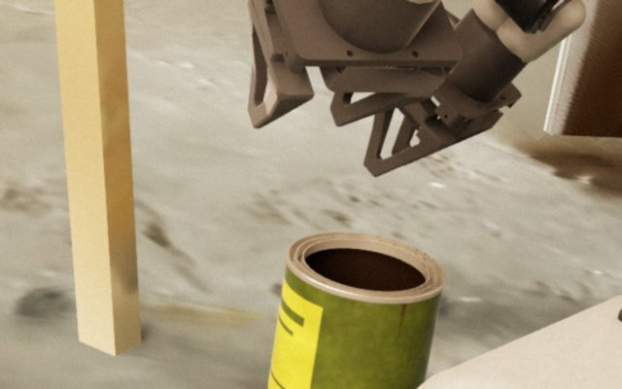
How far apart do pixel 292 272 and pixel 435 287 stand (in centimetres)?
9.0

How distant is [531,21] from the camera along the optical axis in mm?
846

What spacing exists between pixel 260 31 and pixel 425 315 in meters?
0.21

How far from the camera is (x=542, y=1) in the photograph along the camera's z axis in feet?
2.74

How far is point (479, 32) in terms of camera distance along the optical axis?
0.90m

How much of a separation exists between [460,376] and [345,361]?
251 millimetres

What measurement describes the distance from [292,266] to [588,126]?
775 mm

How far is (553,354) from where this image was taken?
22.05 inches

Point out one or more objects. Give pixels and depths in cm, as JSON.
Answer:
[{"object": "long wooden strip", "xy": [110, 223], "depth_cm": 86.6}]

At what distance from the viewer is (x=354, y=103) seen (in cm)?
75.5

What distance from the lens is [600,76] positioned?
4.808 feet

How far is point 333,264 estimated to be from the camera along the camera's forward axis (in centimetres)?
86.4

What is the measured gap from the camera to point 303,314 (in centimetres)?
78.8

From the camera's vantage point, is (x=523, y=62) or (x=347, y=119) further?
(x=523, y=62)

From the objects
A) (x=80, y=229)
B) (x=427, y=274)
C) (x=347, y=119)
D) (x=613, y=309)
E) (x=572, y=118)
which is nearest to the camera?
(x=613, y=309)

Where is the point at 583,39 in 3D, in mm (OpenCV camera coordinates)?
(304, -173, 1442)

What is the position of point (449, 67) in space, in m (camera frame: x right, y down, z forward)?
(0.075, -0.069, 0.701)

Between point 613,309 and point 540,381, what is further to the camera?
point 613,309
